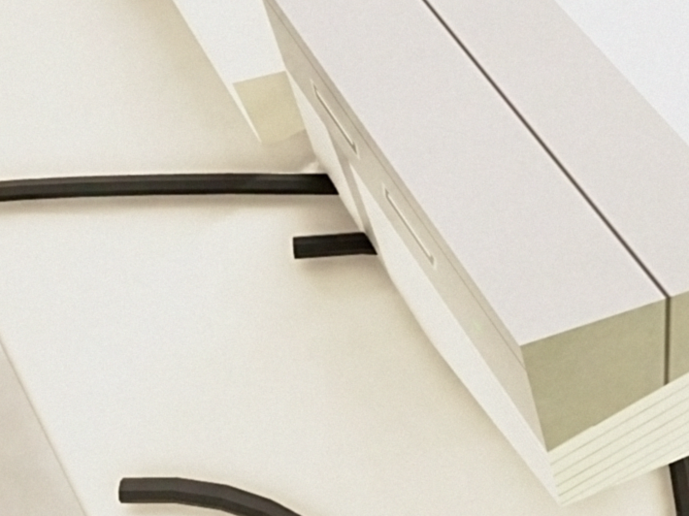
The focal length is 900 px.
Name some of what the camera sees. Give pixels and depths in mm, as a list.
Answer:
- rectangular block [663, 290]: 104 mm
- cables [12, 186]: 198 mm

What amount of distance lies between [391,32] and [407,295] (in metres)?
0.069

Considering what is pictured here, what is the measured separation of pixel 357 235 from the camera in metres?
0.188

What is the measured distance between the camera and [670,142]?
0.118m

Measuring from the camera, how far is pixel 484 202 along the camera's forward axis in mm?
107

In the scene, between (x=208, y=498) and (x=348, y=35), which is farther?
(x=208, y=498)

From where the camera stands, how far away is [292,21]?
0.395 feet

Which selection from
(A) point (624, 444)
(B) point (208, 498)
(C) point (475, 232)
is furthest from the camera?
(B) point (208, 498)

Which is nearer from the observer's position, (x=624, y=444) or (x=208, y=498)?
(x=624, y=444)

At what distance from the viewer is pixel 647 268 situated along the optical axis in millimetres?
105

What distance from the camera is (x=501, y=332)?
0.337ft

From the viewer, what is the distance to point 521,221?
0.107 metres

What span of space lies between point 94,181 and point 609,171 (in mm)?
121

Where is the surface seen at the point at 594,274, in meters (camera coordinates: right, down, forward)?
(0.029, 0.002, 0.104)

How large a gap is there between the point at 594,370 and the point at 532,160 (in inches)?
1.07

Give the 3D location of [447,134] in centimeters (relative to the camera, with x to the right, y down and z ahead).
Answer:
(1.3, -1.6, 11.3)

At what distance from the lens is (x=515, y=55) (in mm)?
123
